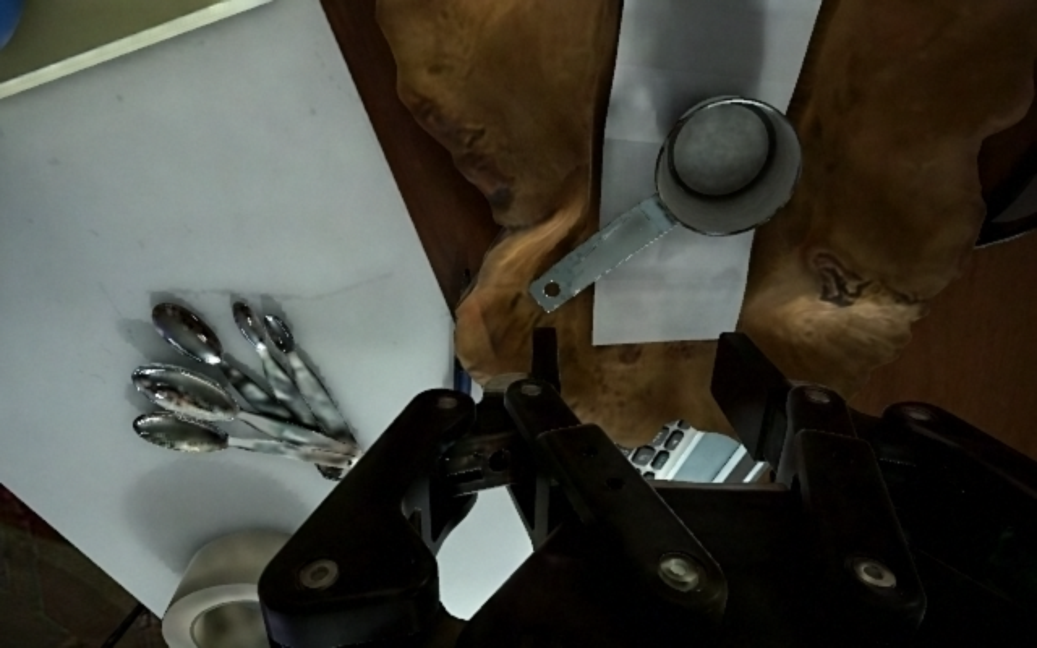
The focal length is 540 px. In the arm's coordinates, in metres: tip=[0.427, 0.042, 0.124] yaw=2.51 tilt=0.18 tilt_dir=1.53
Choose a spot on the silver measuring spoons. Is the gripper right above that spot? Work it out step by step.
Silver measuring spoons: at (187, 404)
Where the gripper would land: (588, 256)
Offset right in the picture ≈ -0.208 m
Offset up in the picture ≈ -0.097 m
Picture right, in the arm's axes = (cos(yaw), sin(yaw)) = (cos(2.51), sin(2.51)) = (-0.807, 0.590)
Picture up, in the arm's axes = (-sin(yaw), cos(yaw)) = (-0.590, -0.807)
Move = offset right × picture right + offset up × picture up = -0.208 × (-0.807, 0.590) + (-0.097) × (-0.590, -0.807) = (0.225, -0.044) m
Target = tip + move = (0.427, 0.042) + (0.225, -0.044) = (0.652, -0.002) m
Distance to move = √(0.225² + (-0.044)²) = 0.229 m
Lined up (within 0.02 m)? 0.229 ≥ 0.02, so no
